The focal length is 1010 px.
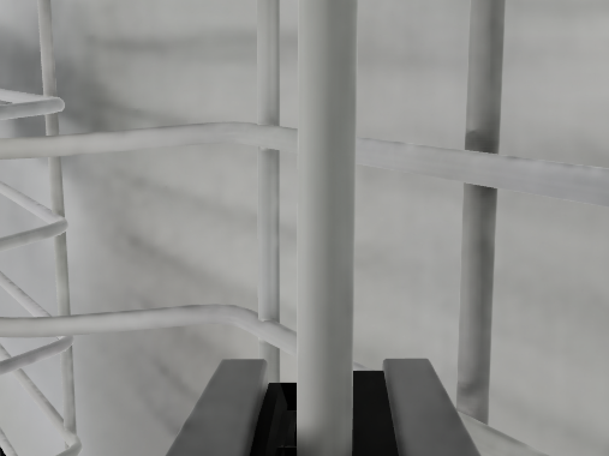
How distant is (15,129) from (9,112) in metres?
0.383

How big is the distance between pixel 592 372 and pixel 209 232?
0.183m

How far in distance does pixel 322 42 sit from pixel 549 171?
0.111ft

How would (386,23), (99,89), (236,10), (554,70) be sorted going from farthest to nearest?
(99,89)
(236,10)
(386,23)
(554,70)

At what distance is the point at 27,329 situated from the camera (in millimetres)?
148

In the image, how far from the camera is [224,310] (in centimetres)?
14.7

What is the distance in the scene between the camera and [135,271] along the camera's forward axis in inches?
17.05

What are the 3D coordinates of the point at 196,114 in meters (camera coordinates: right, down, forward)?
(-0.035, -0.037, 0.335)

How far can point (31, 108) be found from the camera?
0.216 meters

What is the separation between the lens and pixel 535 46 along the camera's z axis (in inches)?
7.25

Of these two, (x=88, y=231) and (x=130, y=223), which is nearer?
(x=130, y=223)

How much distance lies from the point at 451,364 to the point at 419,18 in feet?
0.255

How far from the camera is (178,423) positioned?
1.392ft

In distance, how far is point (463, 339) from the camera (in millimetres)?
108

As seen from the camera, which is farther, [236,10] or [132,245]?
[132,245]

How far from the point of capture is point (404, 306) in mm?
244

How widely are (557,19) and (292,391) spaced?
122mm

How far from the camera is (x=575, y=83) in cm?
17.7

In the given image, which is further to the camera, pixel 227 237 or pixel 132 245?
pixel 132 245

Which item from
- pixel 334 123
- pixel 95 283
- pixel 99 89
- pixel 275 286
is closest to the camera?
pixel 334 123

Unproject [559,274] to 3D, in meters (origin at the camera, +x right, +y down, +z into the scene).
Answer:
(0.048, 0.009, 0.191)

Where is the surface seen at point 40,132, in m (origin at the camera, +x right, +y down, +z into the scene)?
(-0.137, -0.049, 0.529)

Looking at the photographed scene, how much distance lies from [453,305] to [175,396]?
0.219 m
